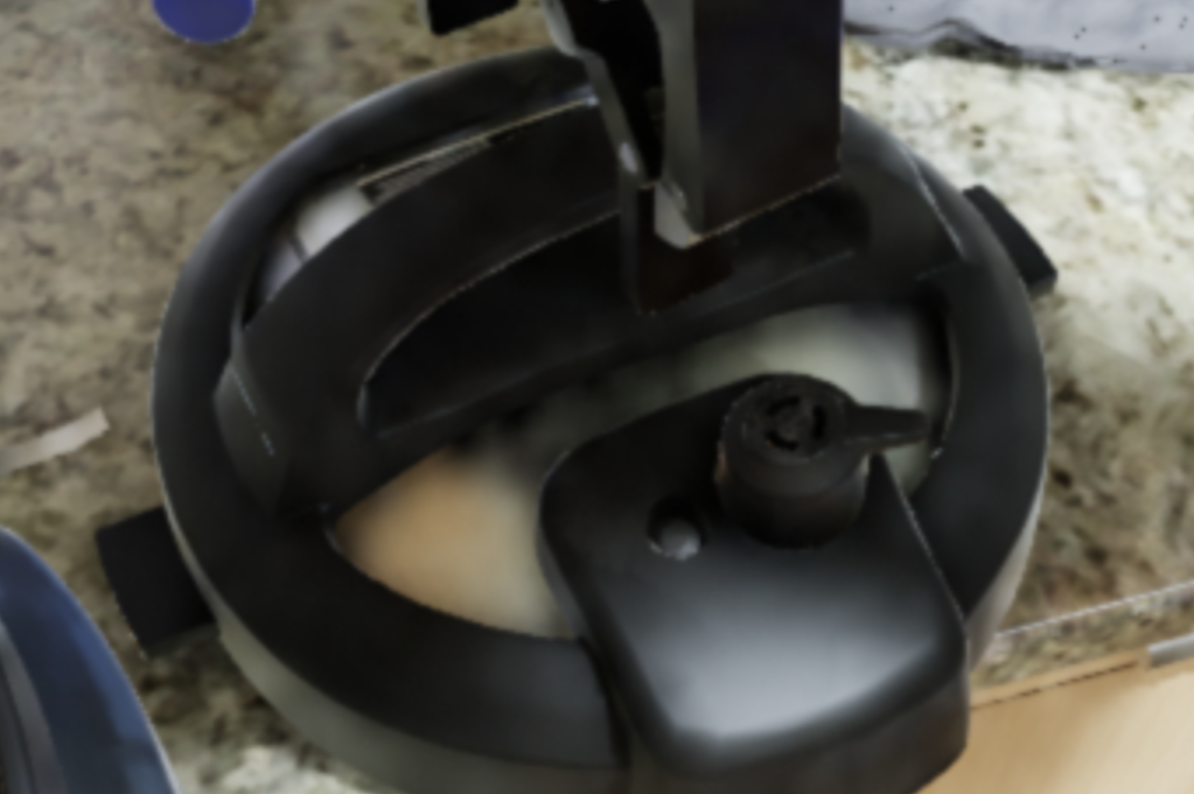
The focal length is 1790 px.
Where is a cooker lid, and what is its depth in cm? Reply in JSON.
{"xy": [505, 641], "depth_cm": 38.4}
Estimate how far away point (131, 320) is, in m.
0.51
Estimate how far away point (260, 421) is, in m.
0.40
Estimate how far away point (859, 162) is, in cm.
41.0
